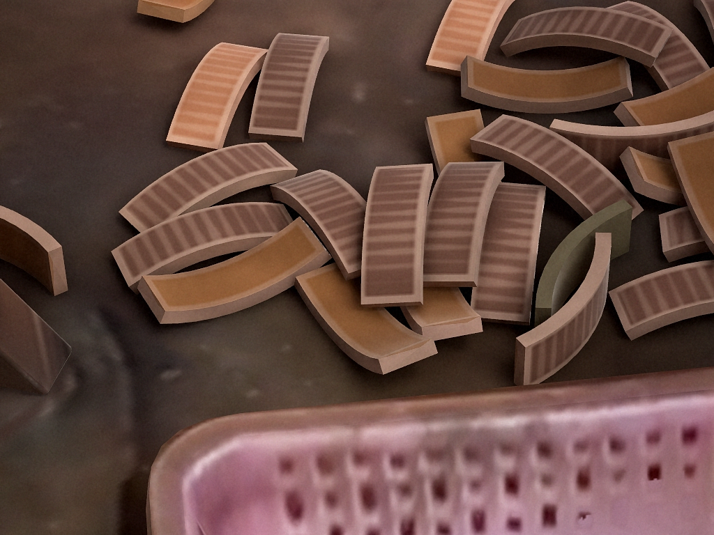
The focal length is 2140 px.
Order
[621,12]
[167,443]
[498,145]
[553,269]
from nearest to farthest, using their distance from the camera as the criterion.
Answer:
[167,443]
[553,269]
[498,145]
[621,12]

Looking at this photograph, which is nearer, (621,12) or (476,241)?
(476,241)

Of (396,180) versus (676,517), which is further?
(396,180)

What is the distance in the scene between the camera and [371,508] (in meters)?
0.646

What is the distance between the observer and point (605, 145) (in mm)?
802

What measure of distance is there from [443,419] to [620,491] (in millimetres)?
62

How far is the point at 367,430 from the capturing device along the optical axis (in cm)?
63.6

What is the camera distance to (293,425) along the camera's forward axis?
0.635m

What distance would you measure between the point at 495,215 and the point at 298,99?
10.8 cm

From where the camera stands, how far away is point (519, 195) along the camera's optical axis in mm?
784

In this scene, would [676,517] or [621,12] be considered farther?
[621,12]

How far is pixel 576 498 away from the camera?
2.143ft

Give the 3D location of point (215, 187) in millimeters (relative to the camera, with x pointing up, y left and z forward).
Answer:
(30, 53, 794)

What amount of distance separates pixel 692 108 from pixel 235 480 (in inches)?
11.26

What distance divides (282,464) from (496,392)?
0.068m

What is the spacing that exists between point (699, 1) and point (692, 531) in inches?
11.70

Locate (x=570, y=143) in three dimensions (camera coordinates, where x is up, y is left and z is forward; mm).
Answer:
(46, -80, 799)

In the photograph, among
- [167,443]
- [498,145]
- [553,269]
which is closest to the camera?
[167,443]

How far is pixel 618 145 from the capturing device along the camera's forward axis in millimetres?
802

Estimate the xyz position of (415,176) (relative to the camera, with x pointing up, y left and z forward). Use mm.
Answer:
(33, -21, 778)

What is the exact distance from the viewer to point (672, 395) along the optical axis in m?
0.643

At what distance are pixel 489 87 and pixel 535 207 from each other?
8.3cm

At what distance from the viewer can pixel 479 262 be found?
0.756 meters
